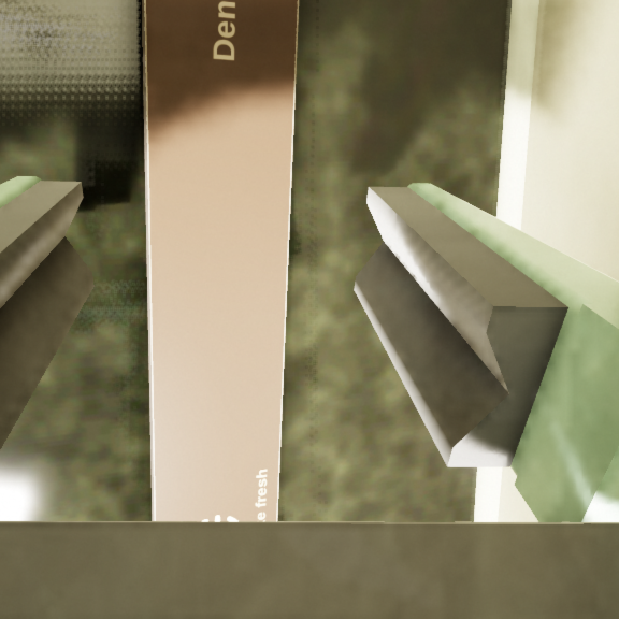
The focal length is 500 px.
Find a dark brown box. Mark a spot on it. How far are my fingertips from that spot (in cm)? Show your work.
Where the fingertips would meet: at (225, 231), depth ≈ 10.1 cm
Dark brown box: at (214, 417), depth ≈ 11.7 cm
Forward = object depth − fingertip depth = 11.7 − 10.1 = 1.6 cm
Right of the fingertips ≈ -0.3 cm
Down from the fingertips ≈ 4.1 cm
Total distance = √(forward² + right² + down²) = √(1.6² + (-0.3)² + 4.1²) = 4.4 cm
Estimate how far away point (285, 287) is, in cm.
11.4
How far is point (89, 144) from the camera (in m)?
0.12
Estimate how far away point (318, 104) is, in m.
0.13
